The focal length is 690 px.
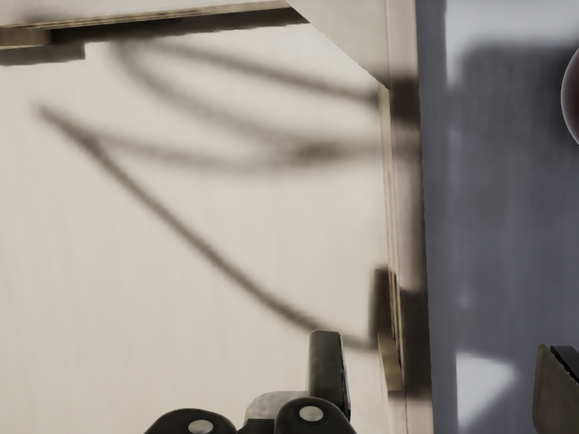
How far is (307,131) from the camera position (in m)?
0.252

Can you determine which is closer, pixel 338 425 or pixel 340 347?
pixel 338 425

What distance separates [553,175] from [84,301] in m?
0.186

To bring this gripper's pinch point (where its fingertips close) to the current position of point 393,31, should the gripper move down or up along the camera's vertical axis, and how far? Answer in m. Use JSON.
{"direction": "up", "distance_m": 0.089}

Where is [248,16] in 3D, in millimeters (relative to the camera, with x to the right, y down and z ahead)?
(-14, -70, 243)

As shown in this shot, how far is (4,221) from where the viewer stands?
26.7 cm

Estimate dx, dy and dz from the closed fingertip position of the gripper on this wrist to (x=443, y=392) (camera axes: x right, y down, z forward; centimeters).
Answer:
(2.8, 3.4, 11.4)

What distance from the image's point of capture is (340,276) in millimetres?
266

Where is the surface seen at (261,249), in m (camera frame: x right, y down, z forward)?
(-0.011, 0.013, 0.265)

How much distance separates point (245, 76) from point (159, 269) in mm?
81

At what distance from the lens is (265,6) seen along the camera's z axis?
22.0 centimetres

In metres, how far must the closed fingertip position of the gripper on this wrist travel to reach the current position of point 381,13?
0.099

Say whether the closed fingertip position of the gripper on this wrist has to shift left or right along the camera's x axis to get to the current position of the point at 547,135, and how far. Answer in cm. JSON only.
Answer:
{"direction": "right", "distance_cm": 6.0}

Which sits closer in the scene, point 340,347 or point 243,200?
point 340,347

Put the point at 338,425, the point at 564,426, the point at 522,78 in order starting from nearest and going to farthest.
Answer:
the point at 338,425
the point at 564,426
the point at 522,78

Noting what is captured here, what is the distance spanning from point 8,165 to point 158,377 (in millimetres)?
101

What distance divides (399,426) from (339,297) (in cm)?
5.8

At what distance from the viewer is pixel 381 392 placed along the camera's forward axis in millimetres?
277

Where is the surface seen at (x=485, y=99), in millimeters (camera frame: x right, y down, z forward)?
(71, -43, 252)

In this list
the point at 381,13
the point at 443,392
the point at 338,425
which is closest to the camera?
the point at 338,425

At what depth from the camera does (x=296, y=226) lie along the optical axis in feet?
0.859

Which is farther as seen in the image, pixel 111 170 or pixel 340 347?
pixel 111 170

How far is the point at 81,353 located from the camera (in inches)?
11.02

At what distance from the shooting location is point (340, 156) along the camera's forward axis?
10.01 inches

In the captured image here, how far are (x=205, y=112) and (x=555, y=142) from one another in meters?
0.128

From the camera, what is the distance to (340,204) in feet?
0.849
